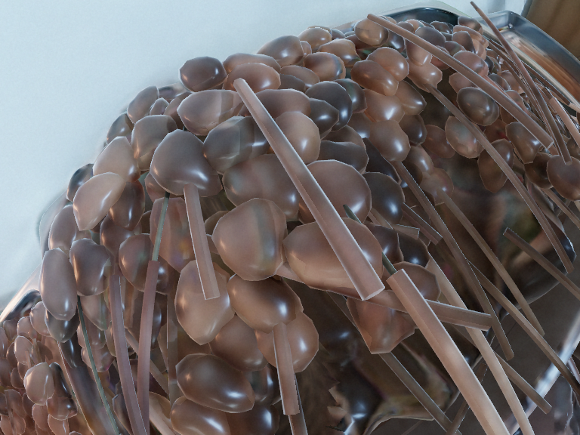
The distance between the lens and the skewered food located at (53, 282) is 0.09 m.
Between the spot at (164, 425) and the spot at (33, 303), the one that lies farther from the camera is the spot at (33, 303).
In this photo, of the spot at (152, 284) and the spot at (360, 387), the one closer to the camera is the spot at (152, 284).
